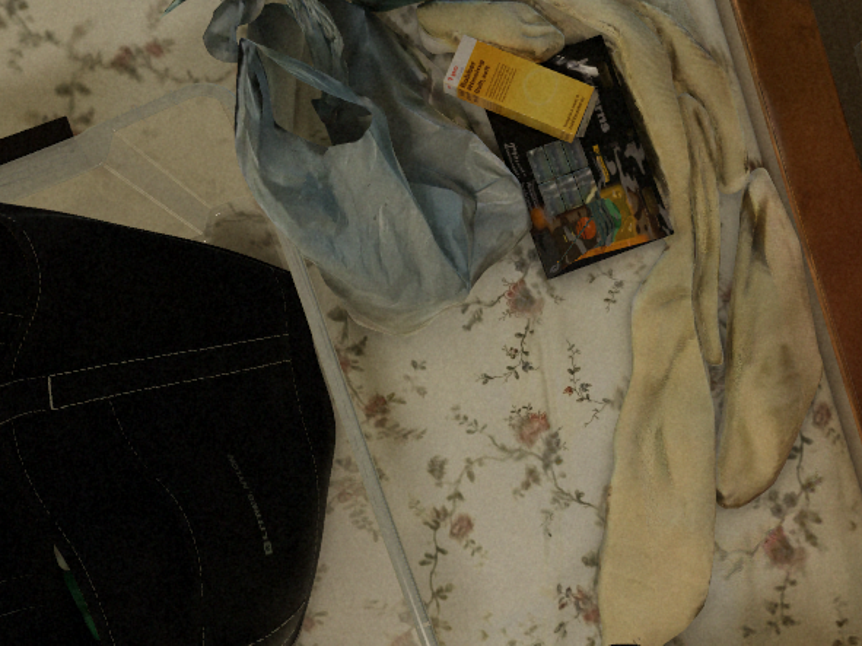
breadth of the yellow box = 5.4 cm.
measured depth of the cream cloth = 106.2 cm.
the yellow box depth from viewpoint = 109.8 cm.
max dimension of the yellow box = 13.4 cm.
